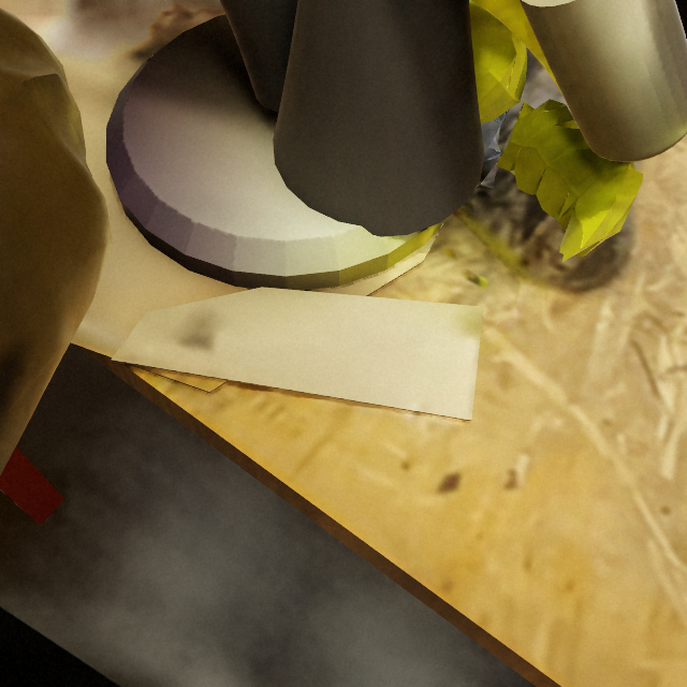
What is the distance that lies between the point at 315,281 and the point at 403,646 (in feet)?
2.645

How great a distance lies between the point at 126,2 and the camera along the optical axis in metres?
0.347

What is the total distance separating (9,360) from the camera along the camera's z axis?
0.092 m

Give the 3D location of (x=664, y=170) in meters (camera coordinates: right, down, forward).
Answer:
(0.132, -0.071, 0.306)

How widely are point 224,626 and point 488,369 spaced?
31.99 inches

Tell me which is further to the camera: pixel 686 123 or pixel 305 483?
pixel 305 483

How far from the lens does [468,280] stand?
0.275 m

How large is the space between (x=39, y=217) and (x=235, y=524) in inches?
38.31

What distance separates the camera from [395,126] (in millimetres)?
227

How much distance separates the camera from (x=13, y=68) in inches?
4.13

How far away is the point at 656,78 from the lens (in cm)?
18.4

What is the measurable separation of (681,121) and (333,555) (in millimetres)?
888

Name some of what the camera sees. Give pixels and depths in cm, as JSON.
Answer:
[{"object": "cream flat strip", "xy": [304, 341], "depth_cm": 25.5}]

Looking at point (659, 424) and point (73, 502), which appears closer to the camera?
point (659, 424)

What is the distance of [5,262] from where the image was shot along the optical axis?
0.296 feet

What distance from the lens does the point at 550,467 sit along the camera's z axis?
0.239 meters

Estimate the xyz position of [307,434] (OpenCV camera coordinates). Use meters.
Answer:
(-0.012, 0.030, 0.243)

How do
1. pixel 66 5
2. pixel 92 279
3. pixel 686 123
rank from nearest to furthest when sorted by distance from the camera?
pixel 92 279 < pixel 686 123 < pixel 66 5
